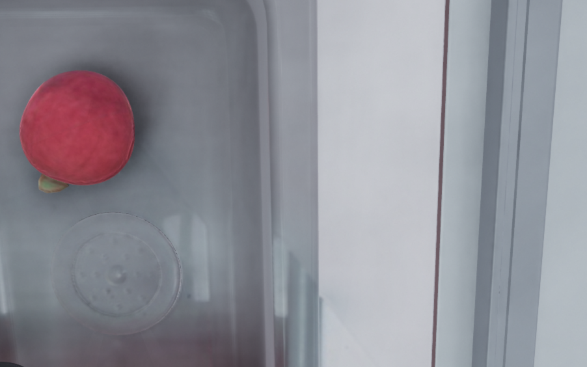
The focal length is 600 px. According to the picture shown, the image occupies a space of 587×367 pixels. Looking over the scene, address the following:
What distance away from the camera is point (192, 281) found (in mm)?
286

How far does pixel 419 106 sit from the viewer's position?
211 millimetres

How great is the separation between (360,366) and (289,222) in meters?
0.065

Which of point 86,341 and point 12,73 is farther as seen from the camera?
point 86,341

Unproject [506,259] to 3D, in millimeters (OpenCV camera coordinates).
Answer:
(75, 27, 210)

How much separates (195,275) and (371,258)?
0.100 m

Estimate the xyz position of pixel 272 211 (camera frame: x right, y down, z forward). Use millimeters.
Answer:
(-8, 10, 217)

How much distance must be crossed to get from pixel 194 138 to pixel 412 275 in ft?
0.378

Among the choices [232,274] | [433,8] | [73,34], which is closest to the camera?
[433,8]

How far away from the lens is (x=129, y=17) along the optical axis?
259 millimetres

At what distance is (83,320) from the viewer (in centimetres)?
28.7

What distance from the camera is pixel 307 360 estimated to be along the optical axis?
227 mm

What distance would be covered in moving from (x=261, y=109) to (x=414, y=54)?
0.216ft

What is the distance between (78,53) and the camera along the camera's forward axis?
26.2cm

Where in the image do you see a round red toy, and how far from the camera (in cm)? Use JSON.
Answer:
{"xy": [55, 131], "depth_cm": 22.3}

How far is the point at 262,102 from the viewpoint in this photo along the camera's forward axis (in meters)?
0.236

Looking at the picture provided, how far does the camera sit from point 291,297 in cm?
22.1

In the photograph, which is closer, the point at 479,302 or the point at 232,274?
the point at 479,302
